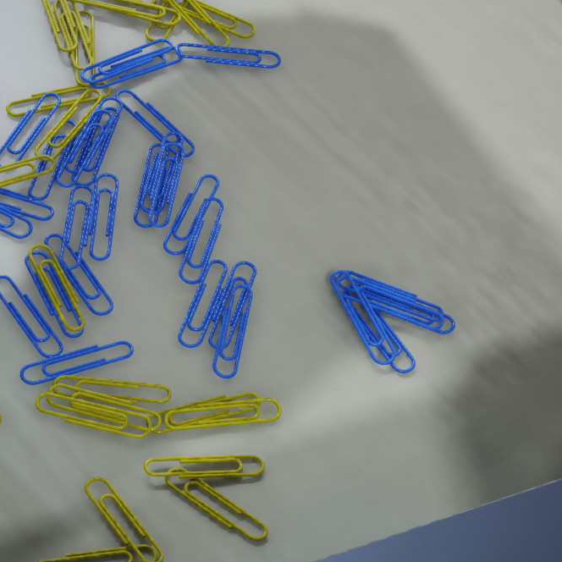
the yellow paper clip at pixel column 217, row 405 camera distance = 104.7 centimeters.
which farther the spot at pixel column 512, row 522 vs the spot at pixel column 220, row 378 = The spot at pixel column 220, row 378.
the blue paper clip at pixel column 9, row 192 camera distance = 111.2 centimeters.
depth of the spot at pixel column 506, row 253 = 111.7 centimeters.
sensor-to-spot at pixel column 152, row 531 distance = 101.0 centimeters.
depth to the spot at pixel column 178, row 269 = 109.5 centimeters.
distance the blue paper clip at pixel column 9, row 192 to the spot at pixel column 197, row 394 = 13.6 centimeters.
